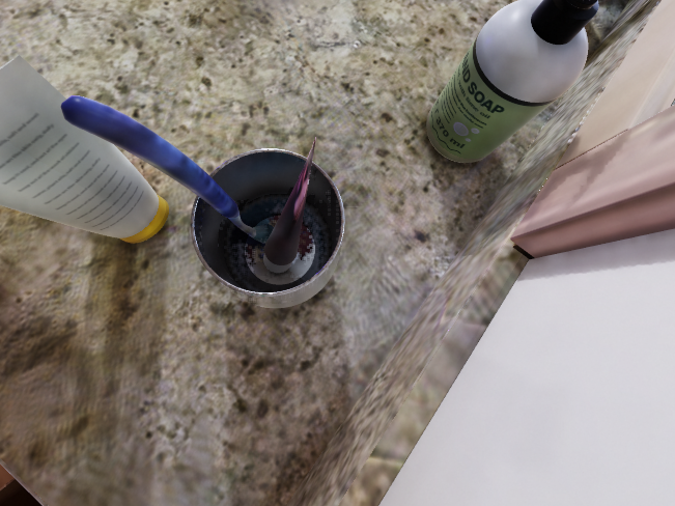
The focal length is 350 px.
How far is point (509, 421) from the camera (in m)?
0.140
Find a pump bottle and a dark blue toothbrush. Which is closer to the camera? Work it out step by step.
Pump bottle: at (499, 88), depth ≈ 22.1 cm
Dark blue toothbrush: at (83, 116), depth ≈ 10.4 cm
Compare the depths: 10.4 < 22.1
Answer: dark blue toothbrush
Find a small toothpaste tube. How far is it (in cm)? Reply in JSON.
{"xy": [278, 241], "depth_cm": 21.3}
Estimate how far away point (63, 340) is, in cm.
25.5
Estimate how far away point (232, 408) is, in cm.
25.3
